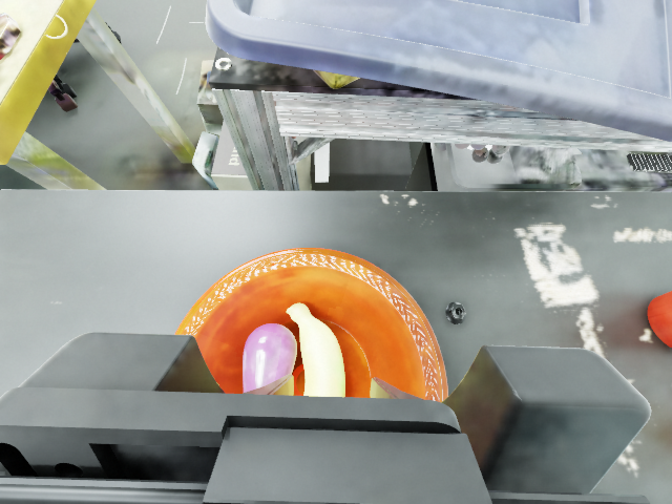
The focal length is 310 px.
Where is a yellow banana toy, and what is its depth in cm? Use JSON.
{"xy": [320, 376], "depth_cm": 20.5}
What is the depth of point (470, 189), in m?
0.374
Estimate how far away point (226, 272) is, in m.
0.264
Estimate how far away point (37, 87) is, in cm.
33.7
